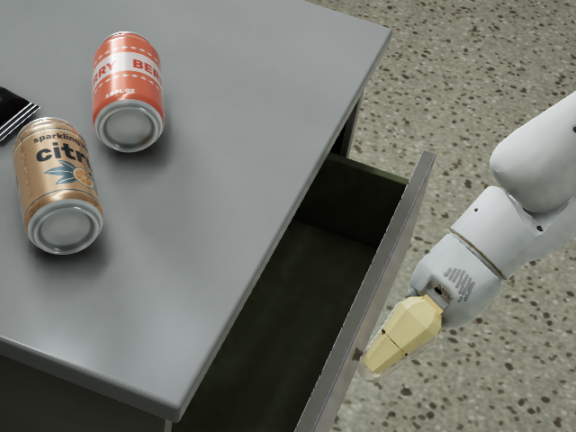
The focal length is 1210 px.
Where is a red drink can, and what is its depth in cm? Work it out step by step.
Position in the image: (128, 109)
Opposite edges: (92, 91), (162, 91)
Span in pixels = 162 - 92 = 70 px
Actual span ≈ 6.4 cm
Distance = focal length * actual span / span in pixels = 1210 * 6.4 / 70 = 110.6 cm
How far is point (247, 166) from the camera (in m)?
1.126
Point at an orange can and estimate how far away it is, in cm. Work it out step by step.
Position in the image: (58, 161)
Opposite edges: (18, 193), (94, 178)
Span in pixels = sqrt((94 - 18)^2 + (193 - 178)^2) = 77 px
Actual span ≈ 6.4 cm
Distance = focal length * actual span / span in pixels = 1210 * 6.4 / 77 = 100.6 cm
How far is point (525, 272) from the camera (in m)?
2.357
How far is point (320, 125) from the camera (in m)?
1.187
